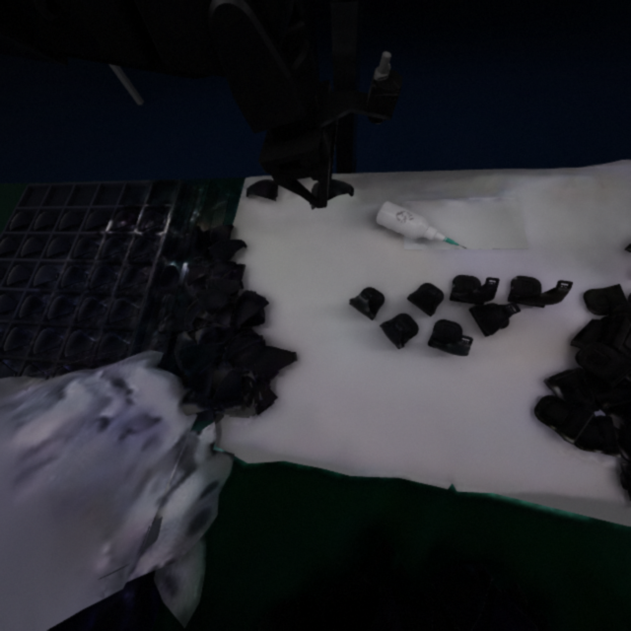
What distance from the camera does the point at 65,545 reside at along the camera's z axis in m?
0.223

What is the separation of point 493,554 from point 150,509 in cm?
37.9

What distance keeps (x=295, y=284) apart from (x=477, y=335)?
0.902 ft

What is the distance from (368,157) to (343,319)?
5.019ft

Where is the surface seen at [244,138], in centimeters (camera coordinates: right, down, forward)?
(-49.8, -123.3, 166.6)

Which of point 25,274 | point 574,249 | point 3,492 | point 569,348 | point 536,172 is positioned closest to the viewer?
point 3,492

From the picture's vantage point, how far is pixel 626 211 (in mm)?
359

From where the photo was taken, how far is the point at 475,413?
0.304m

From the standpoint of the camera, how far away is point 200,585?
0.268m

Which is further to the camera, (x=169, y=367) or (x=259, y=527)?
(x=169, y=367)

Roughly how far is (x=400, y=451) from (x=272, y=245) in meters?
0.361

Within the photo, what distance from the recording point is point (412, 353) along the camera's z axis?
0.334 metres

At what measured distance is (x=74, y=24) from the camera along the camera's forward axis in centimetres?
18.6

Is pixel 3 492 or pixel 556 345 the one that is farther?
pixel 556 345

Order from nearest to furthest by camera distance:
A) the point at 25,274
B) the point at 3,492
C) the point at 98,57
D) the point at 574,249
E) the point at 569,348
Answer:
the point at 98,57 < the point at 3,492 < the point at 569,348 < the point at 574,249 < the point at 25,274

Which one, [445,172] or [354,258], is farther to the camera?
[445,172]

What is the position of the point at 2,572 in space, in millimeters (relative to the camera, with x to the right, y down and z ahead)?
(-280, 230, 214)

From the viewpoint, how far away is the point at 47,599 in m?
0.202

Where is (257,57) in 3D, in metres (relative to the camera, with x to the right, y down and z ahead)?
(-0.043, -0.190, 0.176)

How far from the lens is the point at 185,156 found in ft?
5.515

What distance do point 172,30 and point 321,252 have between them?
27.2cm

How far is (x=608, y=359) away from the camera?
0.287 metres

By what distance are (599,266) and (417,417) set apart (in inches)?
13.38
